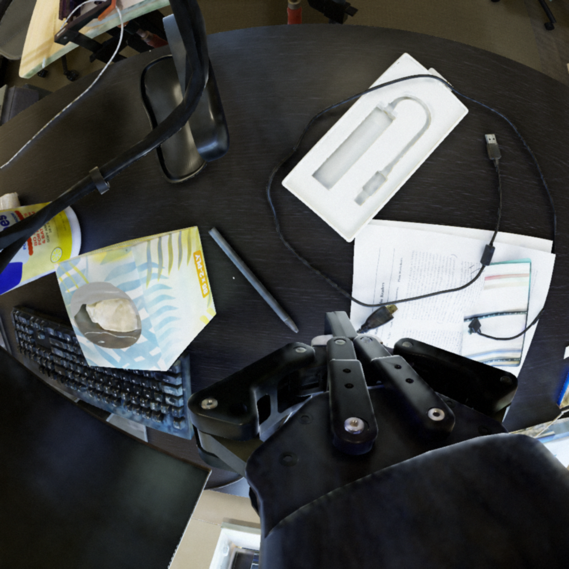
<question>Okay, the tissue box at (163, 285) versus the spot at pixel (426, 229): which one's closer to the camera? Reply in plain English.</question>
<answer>Looks like the tissue box at (163, 285).</answer>
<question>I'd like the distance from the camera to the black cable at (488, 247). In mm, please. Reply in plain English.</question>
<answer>263 millimeters.</answer>
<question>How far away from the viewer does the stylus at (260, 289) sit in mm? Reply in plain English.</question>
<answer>I'd say 321 millimeters.</answer>
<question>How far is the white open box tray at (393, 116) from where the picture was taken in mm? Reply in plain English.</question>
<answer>That's 243 millimeters.</answer>
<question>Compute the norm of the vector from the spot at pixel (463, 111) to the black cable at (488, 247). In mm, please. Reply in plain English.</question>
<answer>Approximately 155 millimeters.</answer>
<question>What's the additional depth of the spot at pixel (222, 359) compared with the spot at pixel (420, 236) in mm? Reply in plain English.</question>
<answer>Around 86 millimeters, I think.</answer>
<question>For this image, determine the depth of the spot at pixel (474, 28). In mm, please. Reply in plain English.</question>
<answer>639 millimeters, roughly.</answer>
